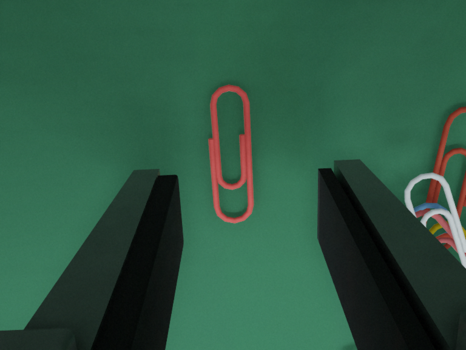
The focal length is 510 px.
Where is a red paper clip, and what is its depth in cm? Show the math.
Position in the image: (246, 144)
Edges: (227, 85), (233, 222)
Apparent span = √((233 − 227)² + (222 − 85)²) = 137 px
Real span ≈ 2.7 cm
Distance = focal length × real span ÷ apparent span = 510 × 2.7 ÷ 137 = 10.1 cm
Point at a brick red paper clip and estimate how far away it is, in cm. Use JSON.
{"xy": [442, 164], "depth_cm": 9.8}
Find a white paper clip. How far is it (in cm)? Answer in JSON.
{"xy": [455, 230], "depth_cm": 9.3}
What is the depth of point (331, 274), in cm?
7.2
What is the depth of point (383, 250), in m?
0.06
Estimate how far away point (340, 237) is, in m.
0.07
